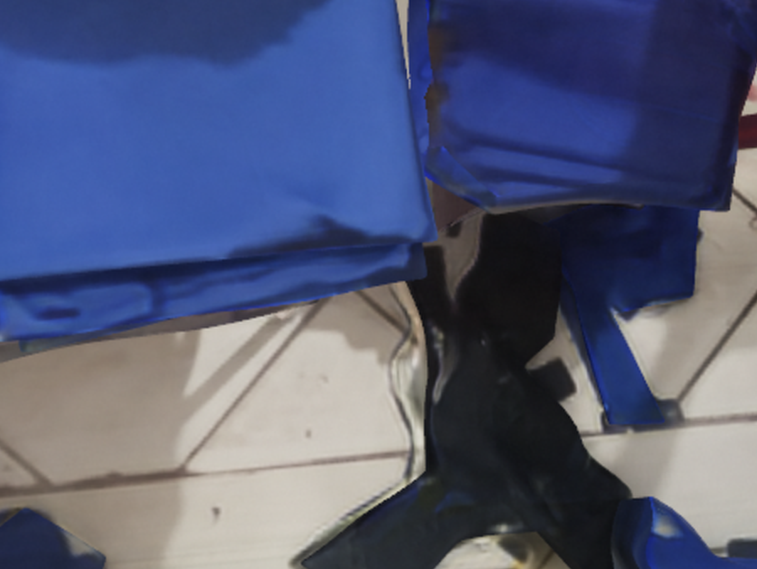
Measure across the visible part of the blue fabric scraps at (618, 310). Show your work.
Physical size: about 25.7 cm
Endpoints: (616, 423), (621, 207)
Apparent size = sqrt((621 - 616)^2 + (423 - 207)^2) = 216 px
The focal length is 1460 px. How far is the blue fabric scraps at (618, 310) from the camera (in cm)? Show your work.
Distance = focal length * physical size / apparent size = 1460 * 25.7 / 216 = 173.7 cm
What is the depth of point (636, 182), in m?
1.432
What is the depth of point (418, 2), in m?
1.408
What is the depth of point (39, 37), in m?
1.100
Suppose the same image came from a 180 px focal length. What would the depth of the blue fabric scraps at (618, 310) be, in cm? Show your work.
Distance = focal length * physical size / apparent size = 180 * 25.7 / 216 = 21.4 cm
